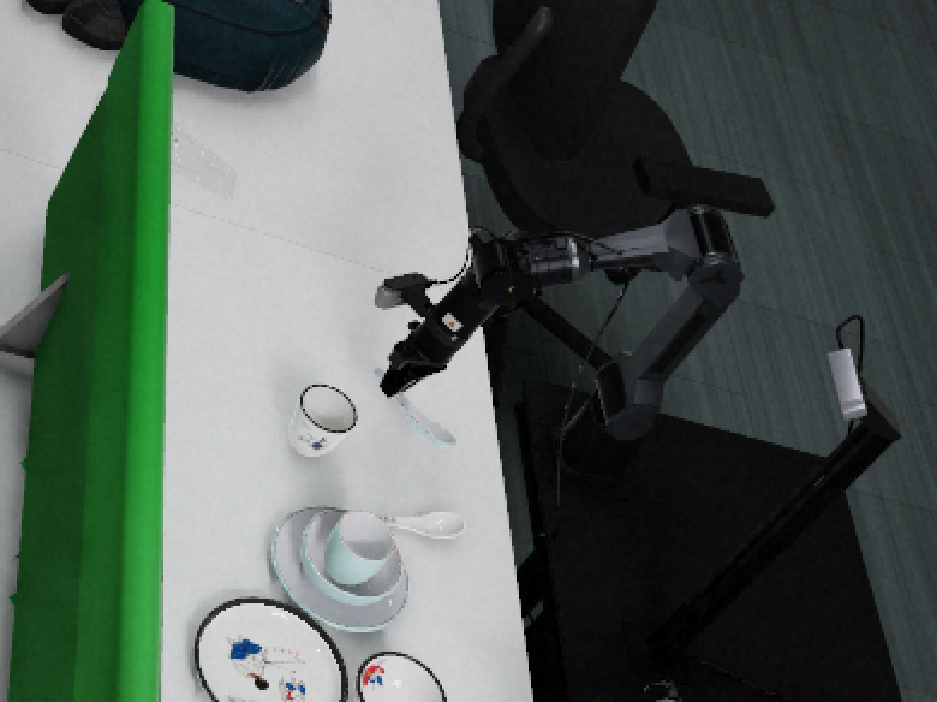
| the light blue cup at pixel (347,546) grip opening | 9 centimeters |
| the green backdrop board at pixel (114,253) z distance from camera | 200 centimeters |
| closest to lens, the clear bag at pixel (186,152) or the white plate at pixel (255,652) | The white plate |
